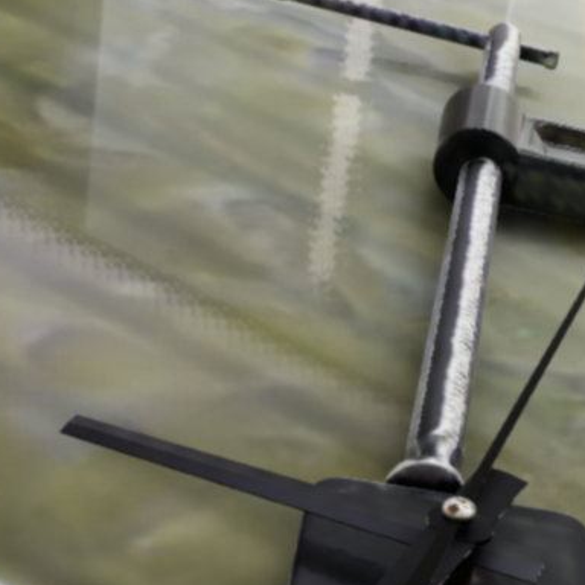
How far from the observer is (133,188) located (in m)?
0.43

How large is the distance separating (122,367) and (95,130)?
124 mm

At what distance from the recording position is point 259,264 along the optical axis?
403 millimetres

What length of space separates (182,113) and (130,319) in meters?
0.12

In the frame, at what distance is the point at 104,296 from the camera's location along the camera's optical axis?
0.38 metres

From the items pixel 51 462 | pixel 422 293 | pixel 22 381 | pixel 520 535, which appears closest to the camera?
pixel 520 535

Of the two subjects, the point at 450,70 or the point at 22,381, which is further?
the point at 450,70

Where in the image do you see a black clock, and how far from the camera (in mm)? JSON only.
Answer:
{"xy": [474, 578], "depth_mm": 274}

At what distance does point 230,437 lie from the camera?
1.099 feet

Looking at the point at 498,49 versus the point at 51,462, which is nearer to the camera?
the point at 51,462

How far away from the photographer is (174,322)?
1.222 ft

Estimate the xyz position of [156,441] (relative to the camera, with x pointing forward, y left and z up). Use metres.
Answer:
(0.291, 0.026, -0.028)

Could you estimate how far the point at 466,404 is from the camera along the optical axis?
1.077ft

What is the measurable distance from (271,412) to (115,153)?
12.9cm

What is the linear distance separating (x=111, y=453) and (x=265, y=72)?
8.62 inches

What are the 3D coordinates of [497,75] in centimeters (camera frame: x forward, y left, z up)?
(49.3, -6.5, 6.9)

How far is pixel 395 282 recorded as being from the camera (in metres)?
0.40

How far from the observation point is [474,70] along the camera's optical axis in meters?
0.54
